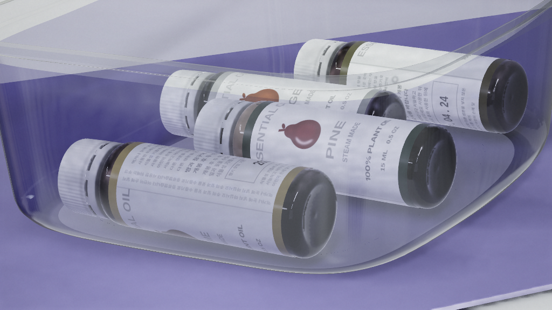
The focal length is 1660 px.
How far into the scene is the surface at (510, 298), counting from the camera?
approximately 41.8 centimeters
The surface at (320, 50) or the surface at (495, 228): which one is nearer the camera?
the surface at (495, 228)
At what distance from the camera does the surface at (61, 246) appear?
approximately 45.8 centimeters
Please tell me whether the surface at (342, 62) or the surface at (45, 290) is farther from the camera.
the surface at (342, 62)
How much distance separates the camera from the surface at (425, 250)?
approximately 44.5 centimeters
